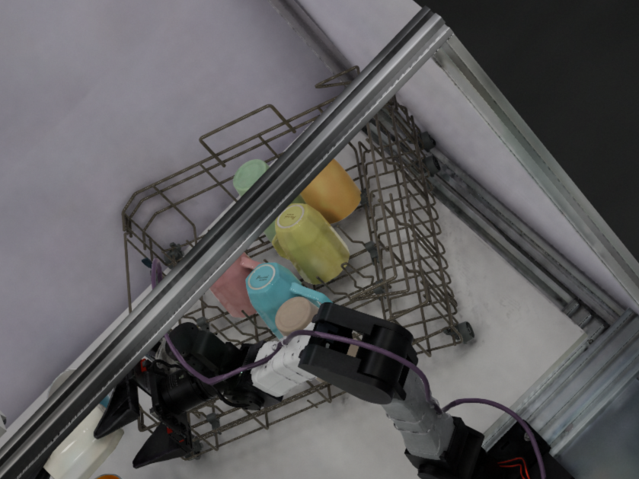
Question: I need the depth offset of the yellow-green cup at column 293, row 225 relative to the point at column 319, row 167, please.
Answer: The gap is 3.6 ft.

Question: how far away is the wire dish rack at column 464, row 332 from the camera in this shot
Answer: About 10.6 ft.

Question: Distance of the point at column 299, row 59 from the lens?
Answer: About 11.8 ft from the camera.

Question: Of the two, the point at column 551, row 32 and the point at column 503, row 442, which one is farther back?
Answer: The point at column 551, row 32 is deeper.

Question: How much distance separates the camera from the point at column 207, row 475?
Answer: 11.1 ft from the camera.

Question: How far does the point at column 193, row 154 lie from the point of view of this shot?
Answer: Depth: 11.7 ft.

